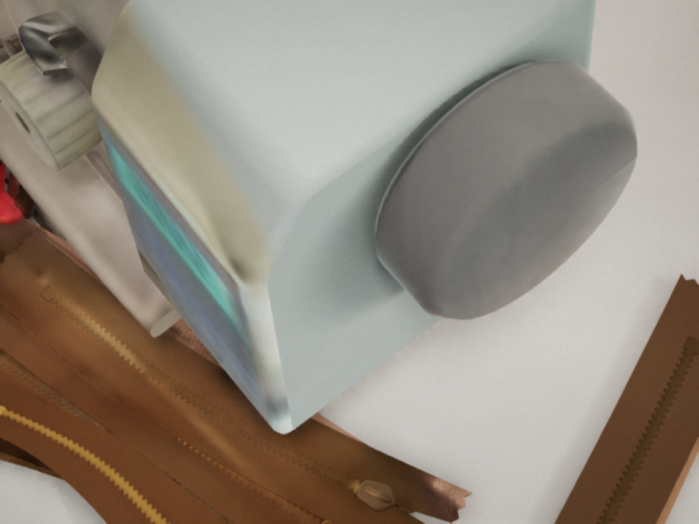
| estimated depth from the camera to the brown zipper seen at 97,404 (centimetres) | 59 |
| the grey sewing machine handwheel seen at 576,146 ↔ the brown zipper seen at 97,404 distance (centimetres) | 25 |
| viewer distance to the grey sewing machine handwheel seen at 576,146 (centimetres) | 42 |
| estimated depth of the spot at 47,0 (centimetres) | 52 |
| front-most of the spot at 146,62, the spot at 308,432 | spot at 146,62 |
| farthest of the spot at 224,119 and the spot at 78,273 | spot at 78,273 |
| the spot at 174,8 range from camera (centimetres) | 43 |
